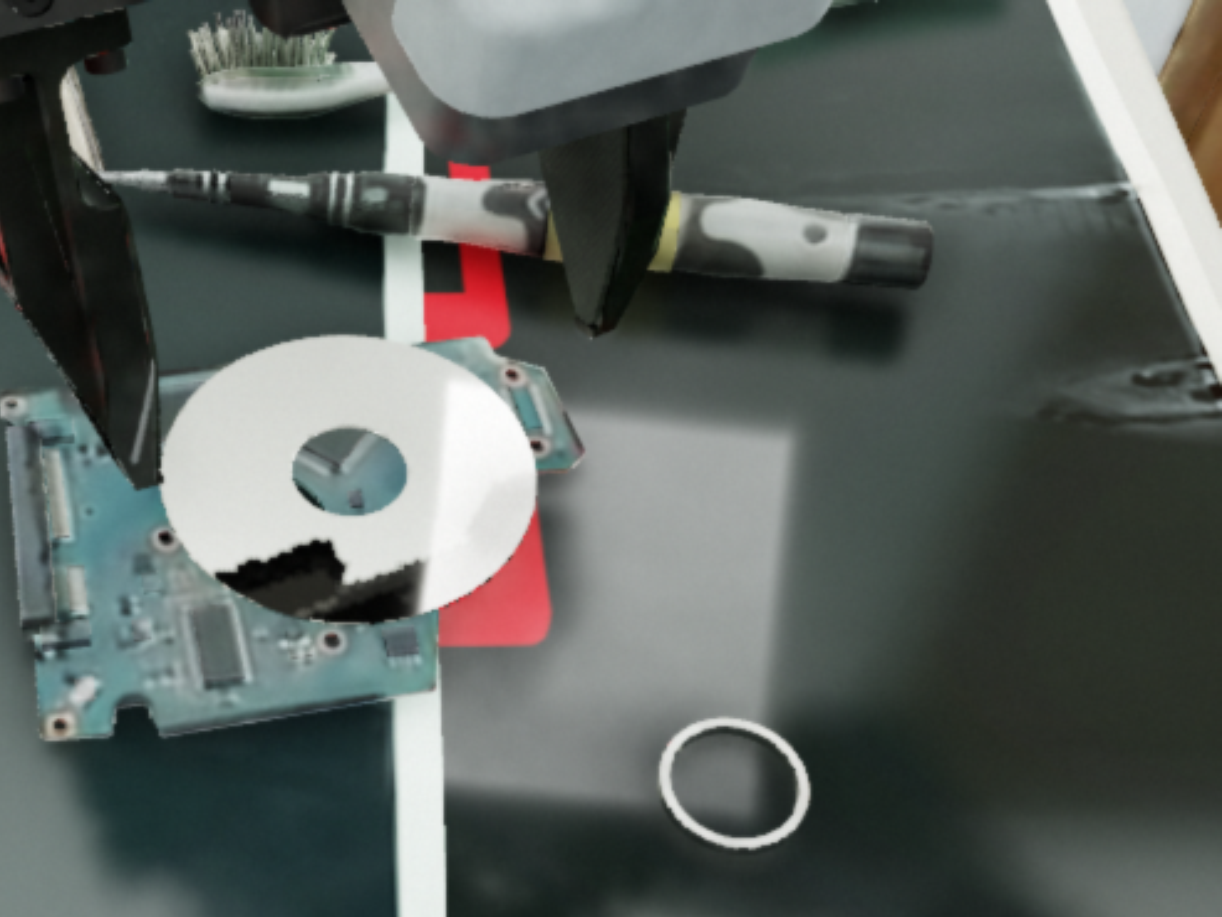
I'm curious how wide the thin white ring is. I need it in m.
Answer:
0.023 meters
Give me the range from the camera to the silver disc. I need it in m.
Answer:
0.328 meters
Could you estimate how far the blue drive circuit board near [97, 633] is from the camera in m?
Answer:
0.295 meters
